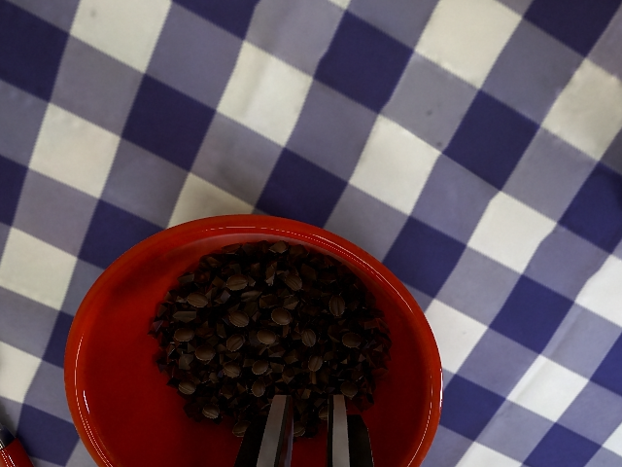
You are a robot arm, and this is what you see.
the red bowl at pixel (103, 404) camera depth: 11.4 cm
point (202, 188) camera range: 14.4 cm
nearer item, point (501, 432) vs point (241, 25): Point (241, 25)
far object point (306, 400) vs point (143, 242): Point (306, 400)
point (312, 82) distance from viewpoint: 13.0 cm
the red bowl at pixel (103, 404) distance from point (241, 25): 20.3 cm
